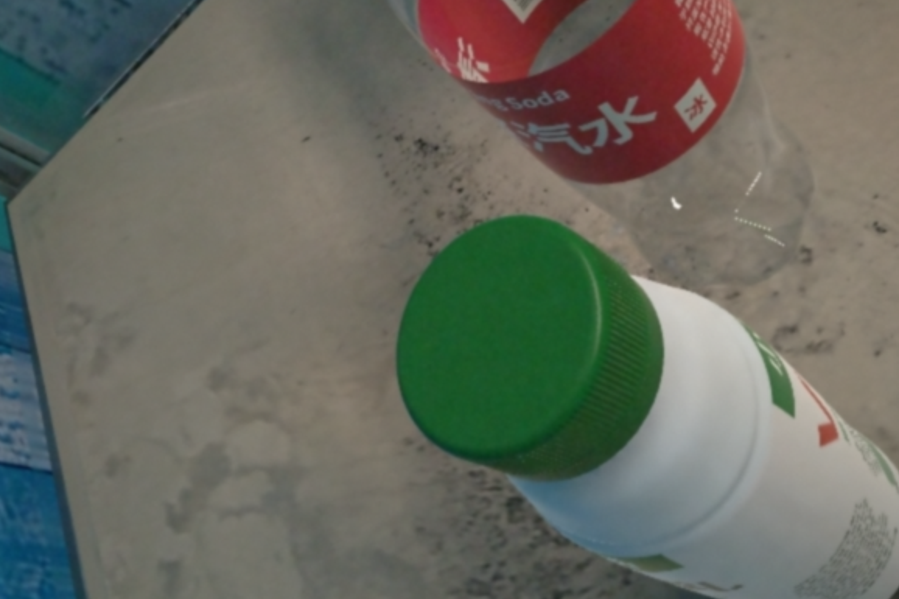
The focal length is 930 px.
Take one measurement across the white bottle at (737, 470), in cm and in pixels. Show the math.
Actual span ≈ 5.1 cm
Edge pixels: (665, 581), (800, 376)
Apparent span = √((800 − 665)² + (581 − 376)²) = 245 px
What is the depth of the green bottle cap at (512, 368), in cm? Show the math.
Actual span ≈ 3.8 cm
Edge pixels: (467, 460), (579, 235)
Apparent span = √((579 − 467)² + (460 − 235)²) = 251 px
Distance = focal length × actual span ÷ apparent span = 930 × 3.8 ÷ 251 = 14.1 cm
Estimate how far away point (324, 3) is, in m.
0.538
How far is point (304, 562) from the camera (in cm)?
40.5
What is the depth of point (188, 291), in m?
0.513
